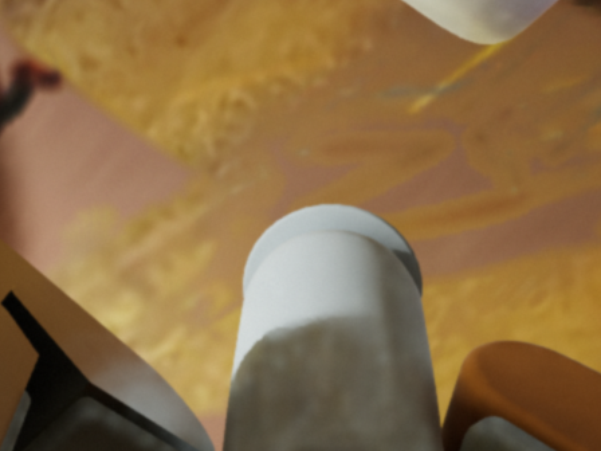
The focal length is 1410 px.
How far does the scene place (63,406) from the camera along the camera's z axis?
13.3cm

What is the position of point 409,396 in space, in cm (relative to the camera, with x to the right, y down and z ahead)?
(1.1, 1.8, 15.3)

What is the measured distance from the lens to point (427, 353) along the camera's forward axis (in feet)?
0.563

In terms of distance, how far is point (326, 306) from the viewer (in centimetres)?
16.6

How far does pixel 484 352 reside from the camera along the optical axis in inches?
6.15

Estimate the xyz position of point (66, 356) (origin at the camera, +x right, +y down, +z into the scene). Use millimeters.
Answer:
(-22, 12, 133)

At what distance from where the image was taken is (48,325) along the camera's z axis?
0.136m

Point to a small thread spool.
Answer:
(313, 285)

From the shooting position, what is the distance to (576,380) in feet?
0.510

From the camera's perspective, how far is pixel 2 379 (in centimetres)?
10.6

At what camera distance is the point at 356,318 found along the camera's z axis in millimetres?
164
